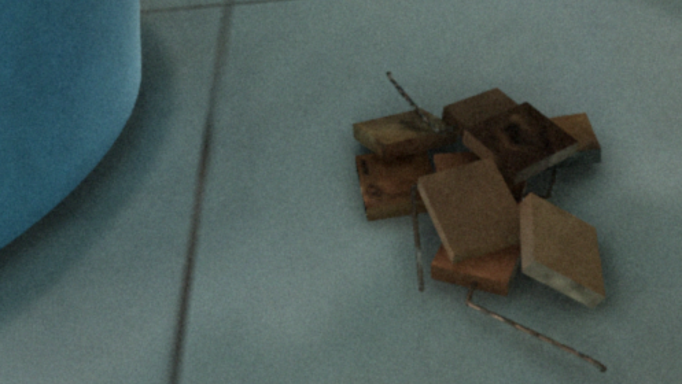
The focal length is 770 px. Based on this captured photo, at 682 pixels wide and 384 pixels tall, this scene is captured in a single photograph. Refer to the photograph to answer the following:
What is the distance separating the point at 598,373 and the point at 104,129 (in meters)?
0.180

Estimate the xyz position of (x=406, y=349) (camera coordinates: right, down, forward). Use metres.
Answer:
(0.018, 0.042, 0.204)

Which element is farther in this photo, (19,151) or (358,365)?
(19,151)

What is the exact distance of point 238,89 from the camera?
12.37 inches

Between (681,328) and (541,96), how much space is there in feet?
0.387

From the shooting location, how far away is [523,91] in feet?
0.962

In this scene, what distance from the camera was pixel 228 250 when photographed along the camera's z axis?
24.1 cm

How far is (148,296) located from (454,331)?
0.089 m

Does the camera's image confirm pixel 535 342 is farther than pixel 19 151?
No

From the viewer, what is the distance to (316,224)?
0.807 feet

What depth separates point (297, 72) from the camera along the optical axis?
12.63 inches

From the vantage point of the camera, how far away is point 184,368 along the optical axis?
8.18 inches

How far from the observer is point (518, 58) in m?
0.313

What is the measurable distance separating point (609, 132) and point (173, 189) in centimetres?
15.4

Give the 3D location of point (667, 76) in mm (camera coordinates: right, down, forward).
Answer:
(128, -46, 291)

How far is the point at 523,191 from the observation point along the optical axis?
0.789 ft
